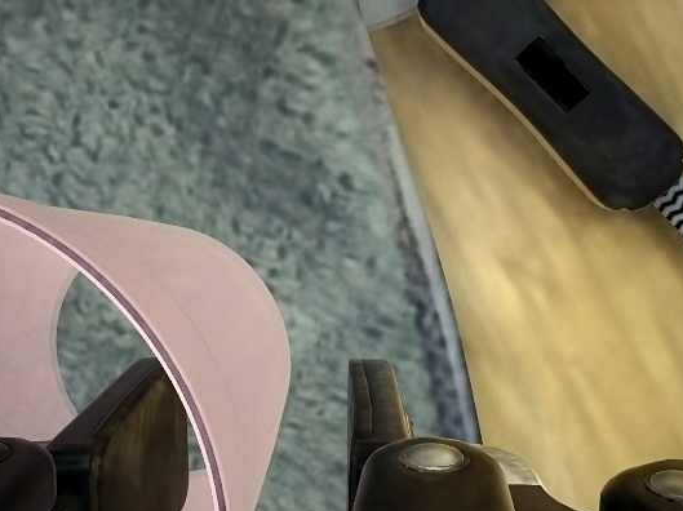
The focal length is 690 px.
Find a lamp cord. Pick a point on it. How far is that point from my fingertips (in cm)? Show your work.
Where the fingertips would meet: pixel (267, 423), depth ≈ 10.4 cm
Lamp cord: pixel (575, 88), depth ≈ 12.7 cm
Ahead = object depth - fingertip depth = 12.7 - 10.4 = 2.3 cm
Right of the fingertips ≈ 5.4 cm
Down from the fingertips ≈ -5.6 cm
Distance = sqrt(ahead^2 + right^2 + down^2) = sqrt(2.3^2 + 5.4^2 + (-5.6)^2) = 8.1 cm
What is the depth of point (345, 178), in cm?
13.6
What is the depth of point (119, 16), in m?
0.143
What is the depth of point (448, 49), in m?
0.137
